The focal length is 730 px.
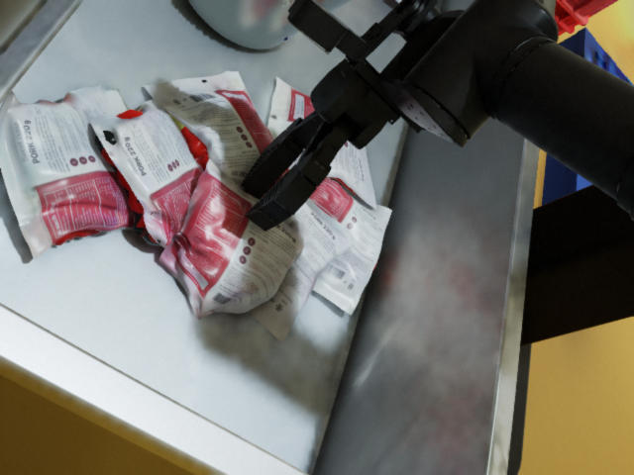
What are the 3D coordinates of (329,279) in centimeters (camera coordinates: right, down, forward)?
(1.5, 5.0, 86.3)

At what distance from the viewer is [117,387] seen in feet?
1.34

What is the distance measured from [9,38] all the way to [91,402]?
195 millimetres

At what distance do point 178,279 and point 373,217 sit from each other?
0.957 feet

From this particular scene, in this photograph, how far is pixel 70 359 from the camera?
0.40 metres

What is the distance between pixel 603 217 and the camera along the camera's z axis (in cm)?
111.6

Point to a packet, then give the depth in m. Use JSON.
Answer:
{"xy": [204, 260], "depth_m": 0.739}

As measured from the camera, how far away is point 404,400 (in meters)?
0.73

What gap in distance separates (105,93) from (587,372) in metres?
1.92

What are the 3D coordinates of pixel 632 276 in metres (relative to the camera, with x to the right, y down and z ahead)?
(0.478, 0.059, 1.112)

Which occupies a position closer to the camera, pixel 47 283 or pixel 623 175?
pixel 623 175

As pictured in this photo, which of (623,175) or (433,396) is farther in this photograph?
(433,396)

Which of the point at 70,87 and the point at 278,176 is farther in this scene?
the point at 278,176

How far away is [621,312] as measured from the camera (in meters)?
1.18

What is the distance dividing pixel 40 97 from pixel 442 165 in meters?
0.50

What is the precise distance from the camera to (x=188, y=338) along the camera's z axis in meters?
0.73

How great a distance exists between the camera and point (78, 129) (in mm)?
686

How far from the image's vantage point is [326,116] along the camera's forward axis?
69.6cm
